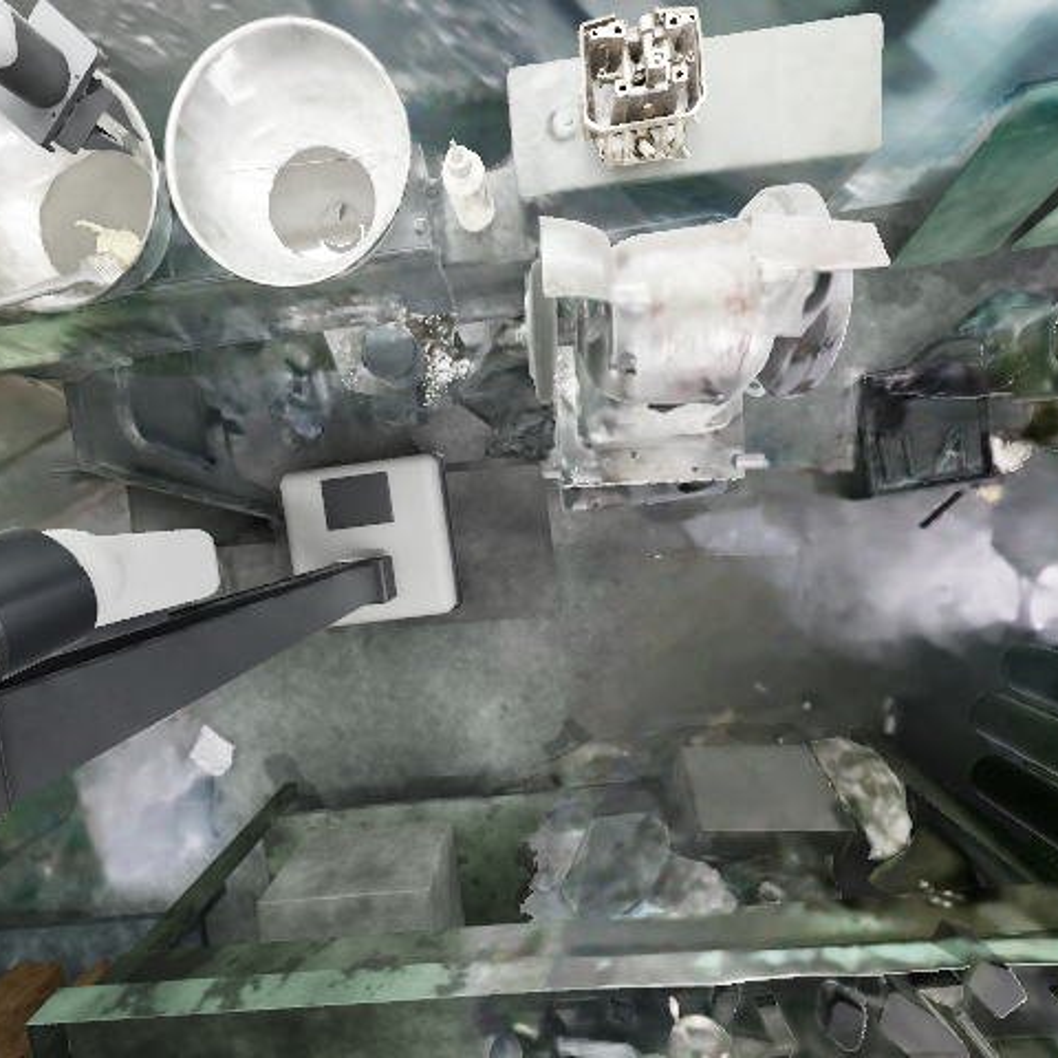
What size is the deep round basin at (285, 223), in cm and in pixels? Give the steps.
Physical span ≈ 31.3 cm
Opposite edges: (163, 152), (411, 152)
Span in pixels = 411 - 163 = 248 px
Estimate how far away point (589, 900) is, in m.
1.13
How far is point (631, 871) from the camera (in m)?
1.15
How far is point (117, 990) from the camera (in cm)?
92.9
